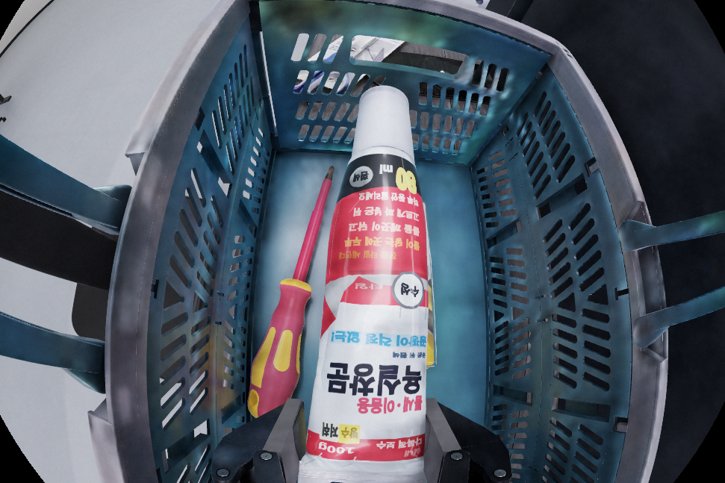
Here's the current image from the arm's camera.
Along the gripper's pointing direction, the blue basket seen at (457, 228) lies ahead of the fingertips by 12 centimeters.
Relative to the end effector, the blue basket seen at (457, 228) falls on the right.
